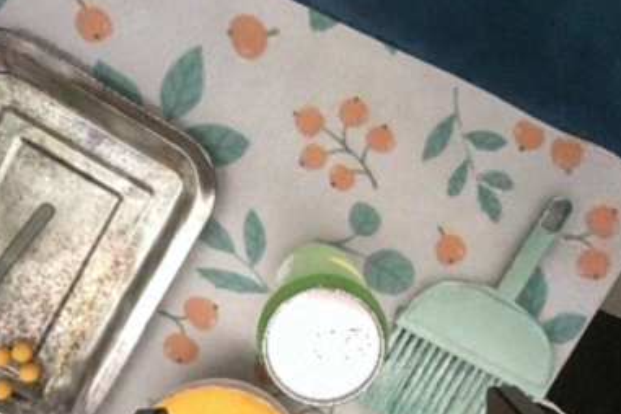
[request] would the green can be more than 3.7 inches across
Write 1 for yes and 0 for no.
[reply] 0
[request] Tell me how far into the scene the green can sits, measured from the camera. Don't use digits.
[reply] Nine inches
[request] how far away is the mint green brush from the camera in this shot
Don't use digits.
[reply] Fourteen inches
